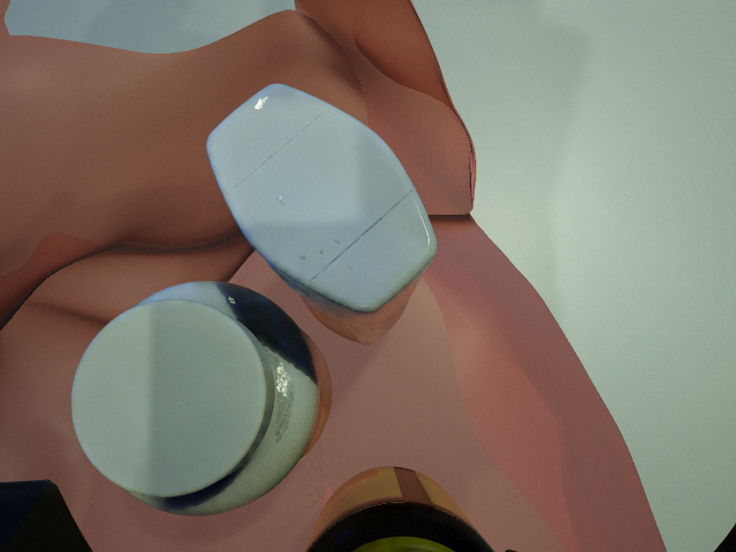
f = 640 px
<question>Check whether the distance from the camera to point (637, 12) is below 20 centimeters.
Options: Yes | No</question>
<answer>No</answer>
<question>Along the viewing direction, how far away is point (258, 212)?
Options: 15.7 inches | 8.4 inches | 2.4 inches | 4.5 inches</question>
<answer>4.5 inches</answer>
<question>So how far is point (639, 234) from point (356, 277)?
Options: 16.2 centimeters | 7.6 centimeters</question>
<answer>16.2 centimeters</answer>
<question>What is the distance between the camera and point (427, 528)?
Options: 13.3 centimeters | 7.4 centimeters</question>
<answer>13.3 centimeters</answer>
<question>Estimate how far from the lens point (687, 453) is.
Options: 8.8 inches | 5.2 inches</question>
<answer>8.8 inches</answer>
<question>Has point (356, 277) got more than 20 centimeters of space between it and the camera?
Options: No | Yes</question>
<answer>No</answer>
